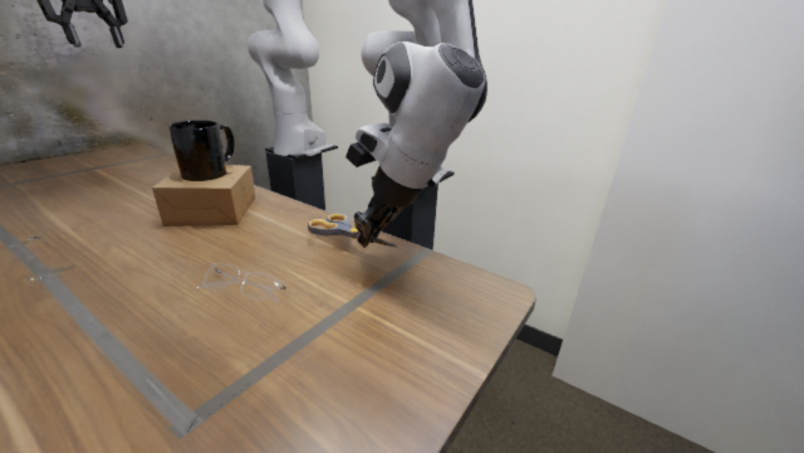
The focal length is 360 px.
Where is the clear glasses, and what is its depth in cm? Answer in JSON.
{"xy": [264, 290], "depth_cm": 52.7}
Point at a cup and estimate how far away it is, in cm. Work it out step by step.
Position in the image: (201, 156)
Edges: (174, 151), (233, 151)
Apparent span = 233 − 174 = 59 px
Real span ≈ 12.9 cm
Depth = focal length × real span / apparent span = 360 × 12.9 / 59 = 78.7 cm
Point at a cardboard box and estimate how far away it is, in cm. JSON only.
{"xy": [204, 206], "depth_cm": 73.5}
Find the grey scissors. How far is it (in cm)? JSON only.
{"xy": [347, 229], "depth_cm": 66.8}
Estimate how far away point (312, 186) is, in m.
1.34
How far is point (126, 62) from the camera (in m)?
1.24
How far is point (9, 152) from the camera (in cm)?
106.9
